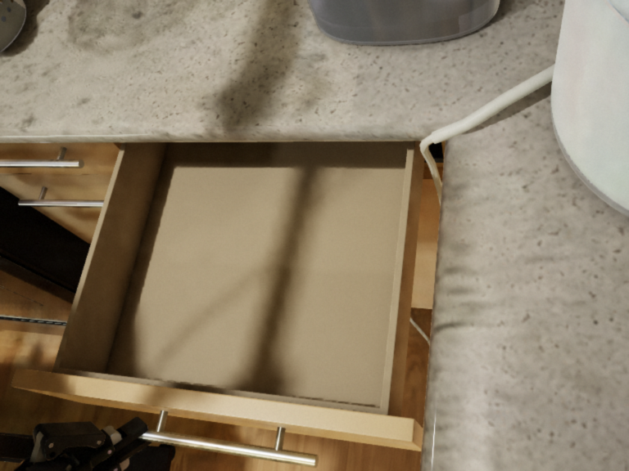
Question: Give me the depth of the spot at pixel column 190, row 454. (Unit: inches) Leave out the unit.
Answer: 54.9

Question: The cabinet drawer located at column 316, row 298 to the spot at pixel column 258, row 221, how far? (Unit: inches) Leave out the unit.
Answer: 5.0

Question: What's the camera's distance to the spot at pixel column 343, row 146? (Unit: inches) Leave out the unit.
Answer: 29.4

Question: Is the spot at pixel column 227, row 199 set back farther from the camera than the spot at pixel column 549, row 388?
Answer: yes

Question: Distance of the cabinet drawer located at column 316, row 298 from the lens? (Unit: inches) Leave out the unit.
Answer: 26.6

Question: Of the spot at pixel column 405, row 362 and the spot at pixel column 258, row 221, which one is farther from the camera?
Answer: spot at pixel column 258, row 221

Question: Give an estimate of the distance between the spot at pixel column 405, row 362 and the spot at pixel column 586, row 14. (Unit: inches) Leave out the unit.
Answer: 14.8

